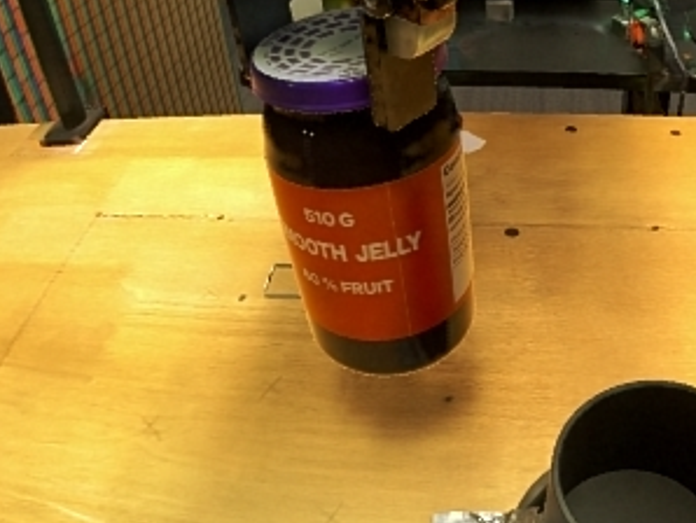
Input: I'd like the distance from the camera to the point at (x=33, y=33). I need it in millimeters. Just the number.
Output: 554
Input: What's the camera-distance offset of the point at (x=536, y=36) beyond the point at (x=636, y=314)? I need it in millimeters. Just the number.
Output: 326
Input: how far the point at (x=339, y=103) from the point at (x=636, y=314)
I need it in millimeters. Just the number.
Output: 236
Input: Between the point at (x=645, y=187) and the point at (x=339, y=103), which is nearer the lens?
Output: point at (x=339, y=103)
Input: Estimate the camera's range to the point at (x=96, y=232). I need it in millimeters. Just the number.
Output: 501
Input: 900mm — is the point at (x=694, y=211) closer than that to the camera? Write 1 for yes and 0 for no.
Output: 1
